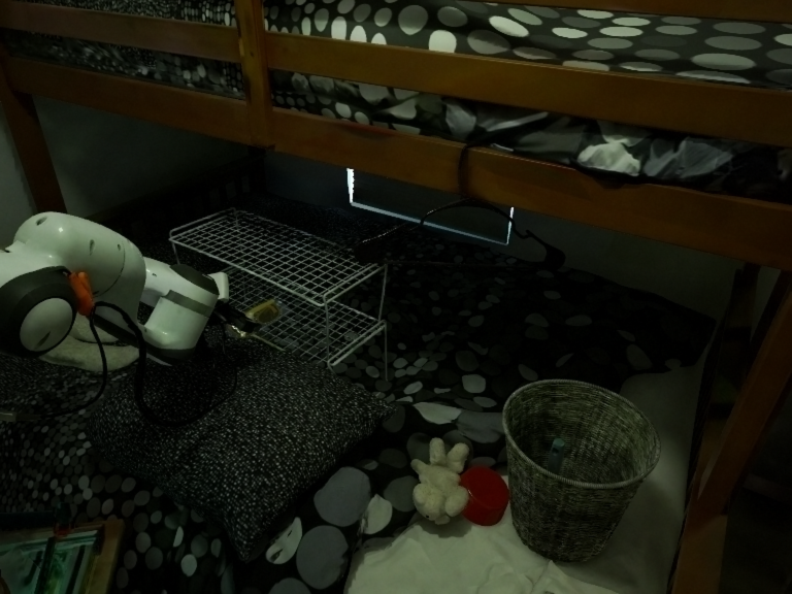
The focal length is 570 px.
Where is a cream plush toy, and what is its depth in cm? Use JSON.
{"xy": [439, 486], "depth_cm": 119.1}
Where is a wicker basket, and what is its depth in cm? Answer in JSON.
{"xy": [587, 533], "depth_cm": 105.6}
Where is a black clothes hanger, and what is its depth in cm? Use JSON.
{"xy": [555, 261], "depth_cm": 111.4}
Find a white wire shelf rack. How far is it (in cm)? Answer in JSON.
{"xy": [363, 335], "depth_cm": 146.9}
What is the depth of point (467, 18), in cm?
97.5
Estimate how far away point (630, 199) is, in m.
0.90
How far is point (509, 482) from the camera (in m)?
1.13
